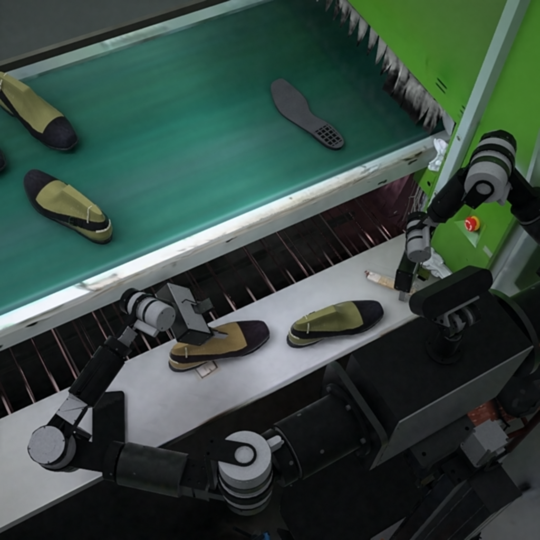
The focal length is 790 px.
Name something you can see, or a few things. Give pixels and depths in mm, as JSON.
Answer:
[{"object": "white rag", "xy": [440, 147], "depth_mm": 2026}, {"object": "olive-yellow shoe", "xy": [26, 105], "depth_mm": 1935}]

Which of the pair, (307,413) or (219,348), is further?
(219,348)

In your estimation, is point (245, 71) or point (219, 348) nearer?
point (219, 348)

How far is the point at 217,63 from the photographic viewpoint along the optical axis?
7.083ft

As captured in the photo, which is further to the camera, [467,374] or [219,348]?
[219,348]

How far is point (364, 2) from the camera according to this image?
2078 millimetres

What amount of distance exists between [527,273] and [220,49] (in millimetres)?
1057

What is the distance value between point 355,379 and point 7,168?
100.3 cm

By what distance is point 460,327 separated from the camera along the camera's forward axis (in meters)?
1.42

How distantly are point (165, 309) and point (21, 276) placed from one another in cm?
39.2

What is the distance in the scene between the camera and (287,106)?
208.0 centimetres

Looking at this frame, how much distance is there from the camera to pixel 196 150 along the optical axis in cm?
198.9

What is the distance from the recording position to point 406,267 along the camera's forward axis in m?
2.00

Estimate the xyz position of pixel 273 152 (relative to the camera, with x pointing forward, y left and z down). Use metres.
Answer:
(2.001, -0.010, -0.299)

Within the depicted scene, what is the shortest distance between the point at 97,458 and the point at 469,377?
75.4cm

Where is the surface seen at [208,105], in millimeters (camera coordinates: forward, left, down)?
(2074, 162, -435)

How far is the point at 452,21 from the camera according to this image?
70.33 inches

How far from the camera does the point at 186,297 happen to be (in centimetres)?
181.5
